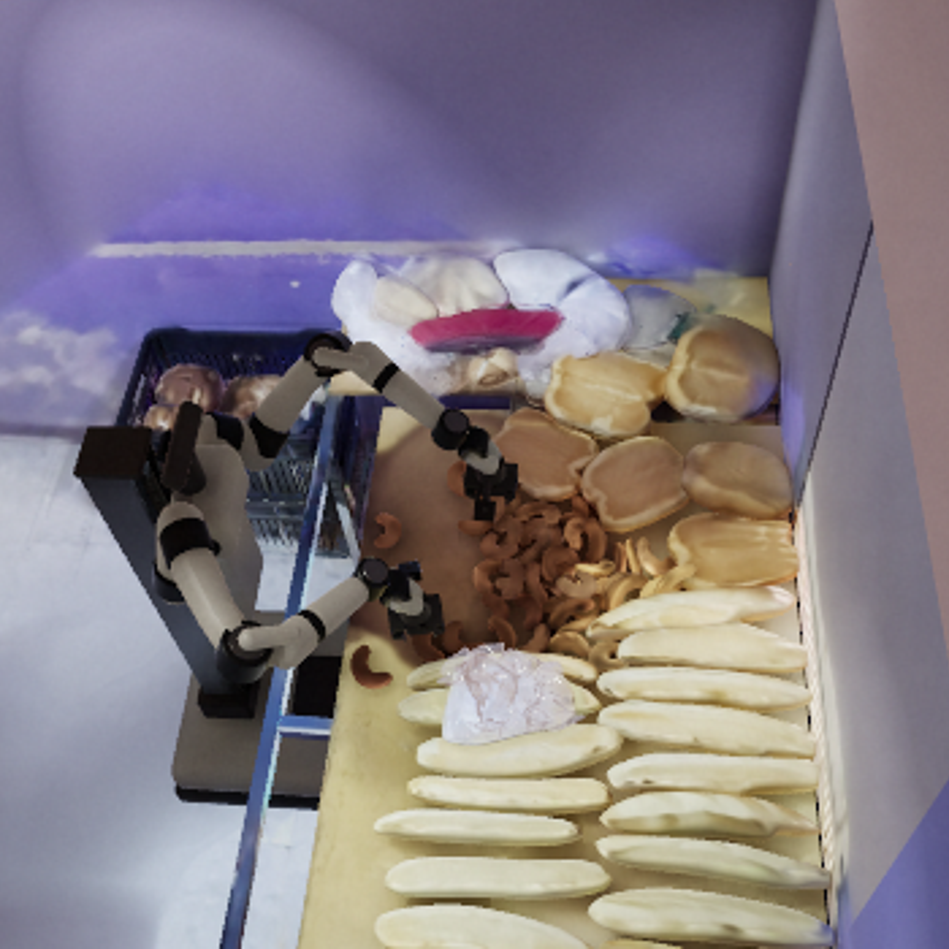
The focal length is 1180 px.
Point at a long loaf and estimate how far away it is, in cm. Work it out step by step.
Pixel: (521, 879)
Endpoints: (387, 875), (610, 881)
Span in the image = √((610 - 387)² + (881 - 875)²) = 223 px
True span ≈ 37.0 cm
Distance = focal length · true span / span in the image = 1180 · 37.0 / 223 = 195.8 cm
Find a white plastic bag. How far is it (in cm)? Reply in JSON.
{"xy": [589, 315], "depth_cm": 264.5}
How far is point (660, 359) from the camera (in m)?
2.650
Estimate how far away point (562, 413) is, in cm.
251.9
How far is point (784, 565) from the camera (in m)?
2.234
